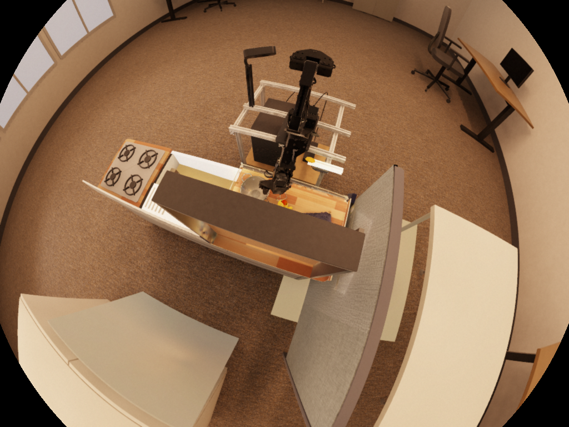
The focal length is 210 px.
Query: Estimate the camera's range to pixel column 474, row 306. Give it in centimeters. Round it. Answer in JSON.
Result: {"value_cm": 40}
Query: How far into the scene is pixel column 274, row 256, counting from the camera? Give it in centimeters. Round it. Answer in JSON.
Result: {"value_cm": 64}
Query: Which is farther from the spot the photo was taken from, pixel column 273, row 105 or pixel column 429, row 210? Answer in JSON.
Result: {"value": "pixel column 429, row 210"}
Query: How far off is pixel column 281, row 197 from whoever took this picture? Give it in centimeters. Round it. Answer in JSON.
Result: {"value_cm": 70}
